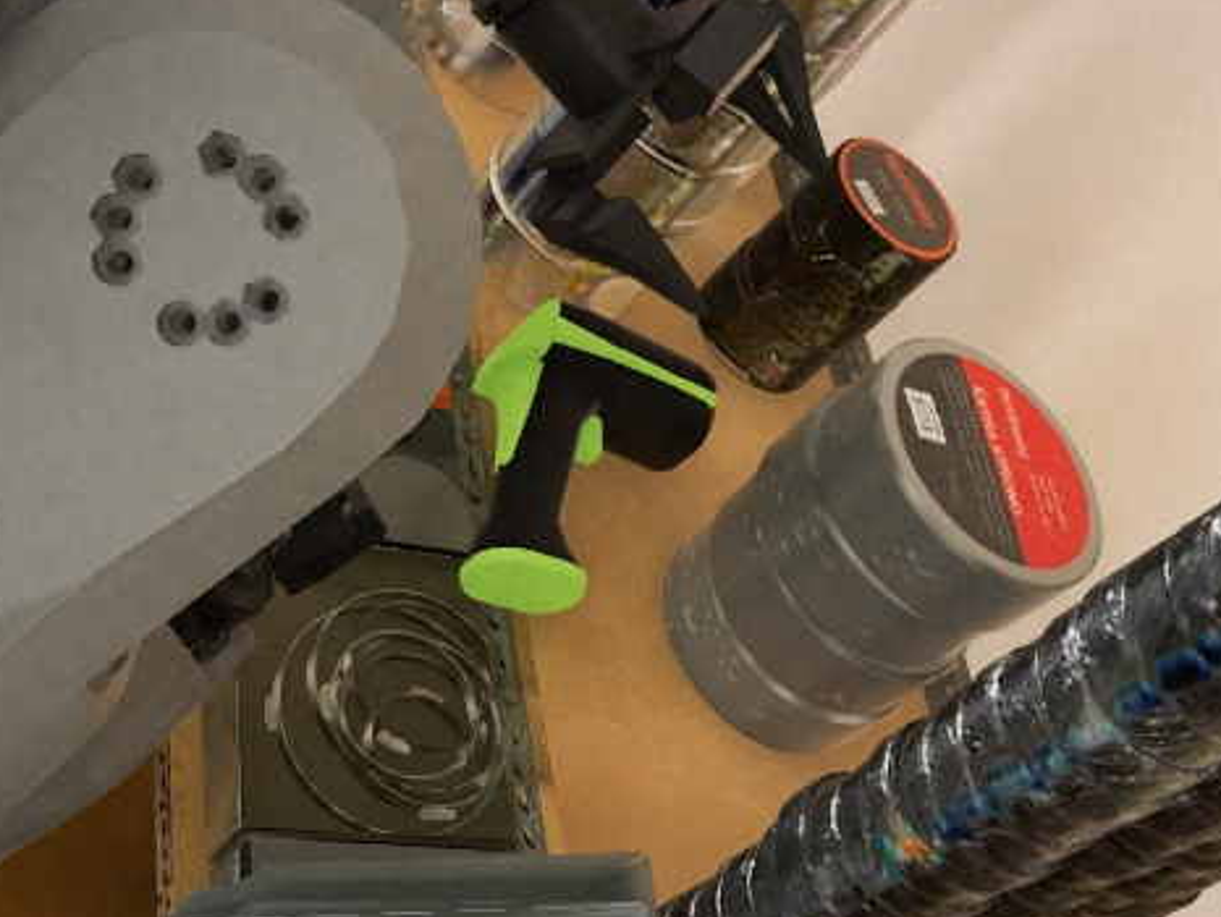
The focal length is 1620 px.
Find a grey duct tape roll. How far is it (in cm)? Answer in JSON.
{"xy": [1023, 514], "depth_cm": 80.9}
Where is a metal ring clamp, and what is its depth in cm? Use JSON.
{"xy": [438, 653], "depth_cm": 140.9}
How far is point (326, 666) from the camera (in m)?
1.394
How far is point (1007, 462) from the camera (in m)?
0.826
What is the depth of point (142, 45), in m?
0.333
